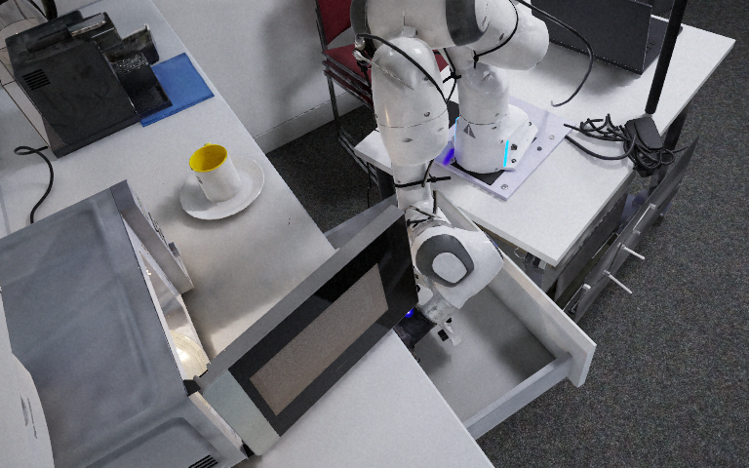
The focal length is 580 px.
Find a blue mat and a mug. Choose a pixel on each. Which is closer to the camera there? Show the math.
Blue mat: pixel (177, 71), depth: about 159.5 cm
Mug: pixel (220, 174), depth: about 119.5 cm
Comparison: 119.5 < 159.5
Closer to the camera: mug
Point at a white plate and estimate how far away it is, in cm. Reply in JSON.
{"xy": [247, 166], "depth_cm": 130.1}
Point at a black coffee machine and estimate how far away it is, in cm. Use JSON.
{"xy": [84, 86], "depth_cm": 135.1}
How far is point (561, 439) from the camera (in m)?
1.715
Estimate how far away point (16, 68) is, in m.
1.265
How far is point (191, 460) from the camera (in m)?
0.791
